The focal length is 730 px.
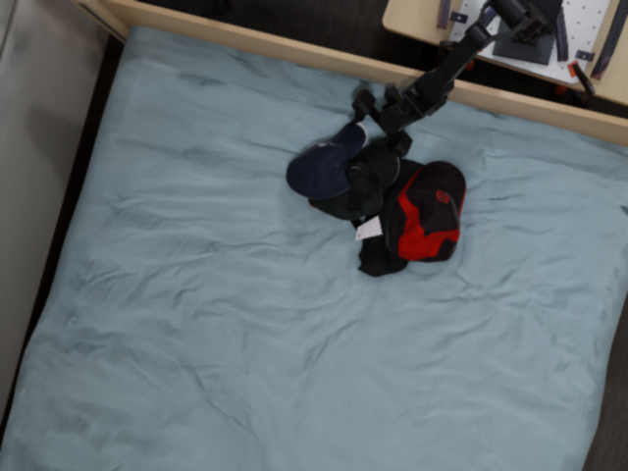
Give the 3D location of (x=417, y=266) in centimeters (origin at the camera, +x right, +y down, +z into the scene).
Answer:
(26.9, 8.0, 189.5)

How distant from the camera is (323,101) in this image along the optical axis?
1926 millimetres

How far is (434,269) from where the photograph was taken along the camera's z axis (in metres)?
1.889

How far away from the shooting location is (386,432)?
1877 mm

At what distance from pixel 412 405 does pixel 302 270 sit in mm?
451

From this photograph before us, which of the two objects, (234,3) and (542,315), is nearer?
(542,315)

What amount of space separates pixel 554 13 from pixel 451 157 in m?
0.432

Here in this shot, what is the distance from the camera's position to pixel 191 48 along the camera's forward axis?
198.6 cm

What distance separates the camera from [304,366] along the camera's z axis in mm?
1914

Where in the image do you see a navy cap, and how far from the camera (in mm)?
(328, 156), 1758 mm

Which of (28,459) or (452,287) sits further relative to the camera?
(28,459)

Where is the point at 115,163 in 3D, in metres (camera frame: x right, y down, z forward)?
(-0.543, -0.197, 1.996)

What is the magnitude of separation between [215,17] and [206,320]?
139.9cm

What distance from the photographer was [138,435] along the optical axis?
195.9cm

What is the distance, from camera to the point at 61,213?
9.127ft

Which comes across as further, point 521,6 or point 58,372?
point 58,372

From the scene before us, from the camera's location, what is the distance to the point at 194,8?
9.344ft

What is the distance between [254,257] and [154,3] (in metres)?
1.420
